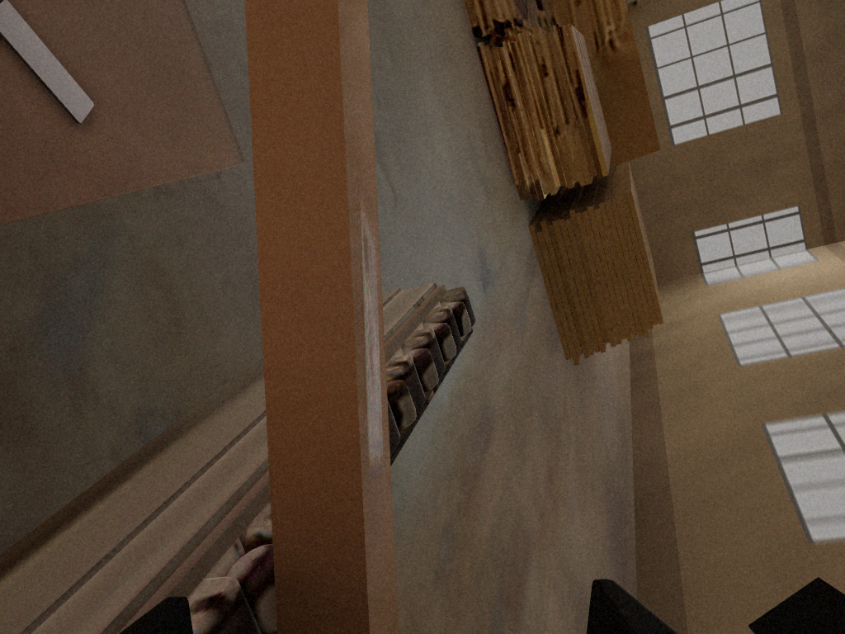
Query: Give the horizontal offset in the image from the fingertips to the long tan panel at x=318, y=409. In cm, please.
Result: left by 1.5
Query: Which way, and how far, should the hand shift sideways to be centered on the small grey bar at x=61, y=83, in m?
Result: left by 0.204
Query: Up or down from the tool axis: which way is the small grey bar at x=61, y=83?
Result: up
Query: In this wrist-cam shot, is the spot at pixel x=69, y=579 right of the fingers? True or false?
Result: False
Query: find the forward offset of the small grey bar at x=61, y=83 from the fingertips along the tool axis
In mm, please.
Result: 350
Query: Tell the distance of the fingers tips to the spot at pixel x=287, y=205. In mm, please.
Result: 77
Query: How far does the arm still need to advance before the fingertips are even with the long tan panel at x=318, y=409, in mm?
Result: 36
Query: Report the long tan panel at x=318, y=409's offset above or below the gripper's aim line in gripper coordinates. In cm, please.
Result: up by 1.7
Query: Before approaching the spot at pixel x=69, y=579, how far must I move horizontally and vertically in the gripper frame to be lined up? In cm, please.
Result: left by 10.9, down by 7.8
